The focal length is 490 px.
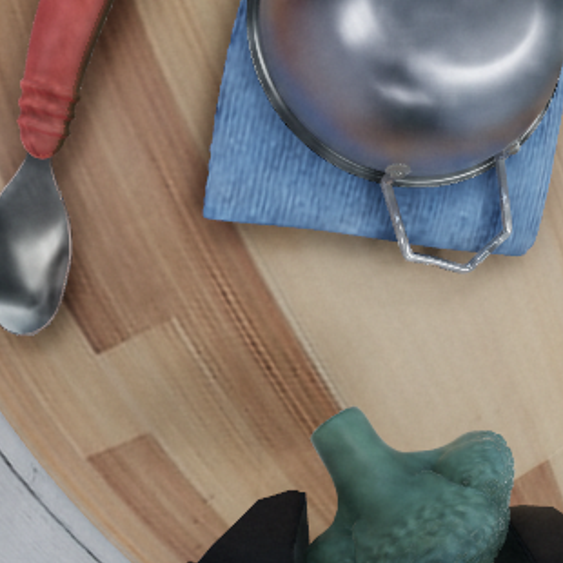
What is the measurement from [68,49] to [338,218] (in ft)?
0.285

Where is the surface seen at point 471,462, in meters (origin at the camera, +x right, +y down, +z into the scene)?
(0.038, 0.040, 0.093)

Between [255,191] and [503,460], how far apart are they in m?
0.090

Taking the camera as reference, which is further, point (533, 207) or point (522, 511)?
point (533, 207)

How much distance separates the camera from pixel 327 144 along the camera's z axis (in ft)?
0.404

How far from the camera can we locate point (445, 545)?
8.0 centimetres

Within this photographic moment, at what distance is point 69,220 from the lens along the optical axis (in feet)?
0.437

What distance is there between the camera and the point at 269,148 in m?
0.125

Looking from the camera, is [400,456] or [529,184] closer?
[400,456]

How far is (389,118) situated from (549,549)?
0.099 meters

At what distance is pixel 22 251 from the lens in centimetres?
13.6

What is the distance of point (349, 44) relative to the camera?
9.4 cm

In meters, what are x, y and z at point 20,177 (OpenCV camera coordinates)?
(-0.078, -0.026, 0.127)

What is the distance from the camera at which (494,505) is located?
0.278 ft

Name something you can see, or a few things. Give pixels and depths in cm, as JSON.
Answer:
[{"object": "green toy vegetable", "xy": [382, 494], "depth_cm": 9.7}, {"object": "spoon", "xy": [37, 280], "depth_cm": 13.7}, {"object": "silver metal pan", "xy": [351, 24], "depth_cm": 9.1}, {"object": "blue cloth", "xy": [240, 164], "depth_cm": 12.6}]

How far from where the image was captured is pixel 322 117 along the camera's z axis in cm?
11.2

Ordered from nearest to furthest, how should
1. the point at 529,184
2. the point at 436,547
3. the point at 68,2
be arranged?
1. the point at 436,547
2. the point at 68,2
3. the point at 529,184

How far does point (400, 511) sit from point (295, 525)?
2.3cm
